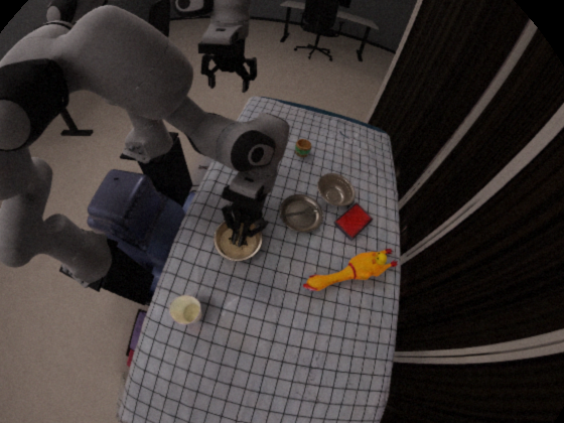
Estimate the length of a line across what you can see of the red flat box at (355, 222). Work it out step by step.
Physical size ≈ 8.6 cm
Endpoints: (344, 212), (363, 230)
Apparent size = sqrt((363 - 344)^2 + (230 - 212)^2) = 26 px
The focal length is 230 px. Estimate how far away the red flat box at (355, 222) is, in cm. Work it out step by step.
Depth = focal length * physical size / apparent size = 230 * 8.6 / 26 = 76.1 cm
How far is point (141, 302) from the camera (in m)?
0.839
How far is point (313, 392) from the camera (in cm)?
51.5
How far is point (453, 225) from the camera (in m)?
0.699
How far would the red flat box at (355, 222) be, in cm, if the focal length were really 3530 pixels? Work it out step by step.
Depth = focal length * physical size / apparent size = 3530 * 8.6 / 26 = 1167.6 cm
